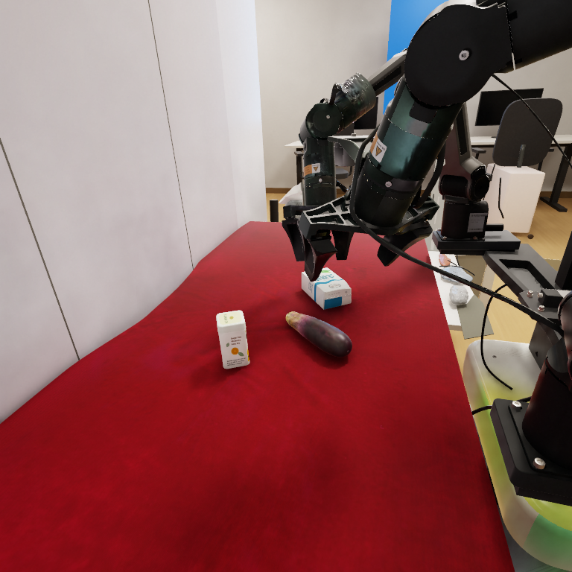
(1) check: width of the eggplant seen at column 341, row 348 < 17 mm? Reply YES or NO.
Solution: NO
